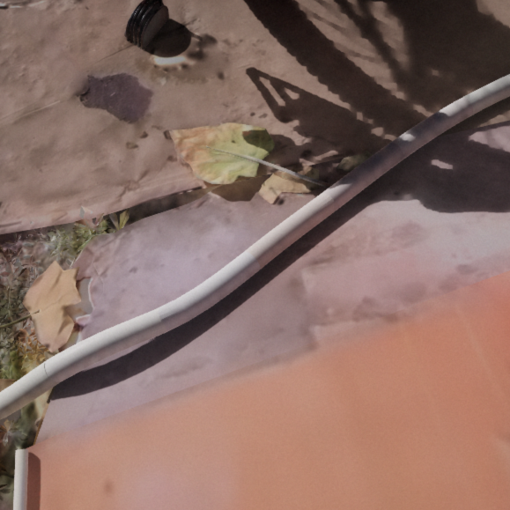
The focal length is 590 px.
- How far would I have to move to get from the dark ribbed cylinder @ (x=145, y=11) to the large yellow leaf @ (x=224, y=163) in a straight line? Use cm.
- approx. 30.5 centimeters
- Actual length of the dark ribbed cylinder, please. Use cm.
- approx. 7.9 centimeters
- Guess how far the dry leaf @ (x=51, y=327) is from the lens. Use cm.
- approx. 71.6 centimeters
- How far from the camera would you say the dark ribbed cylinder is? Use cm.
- approx. 93.0 centimeters
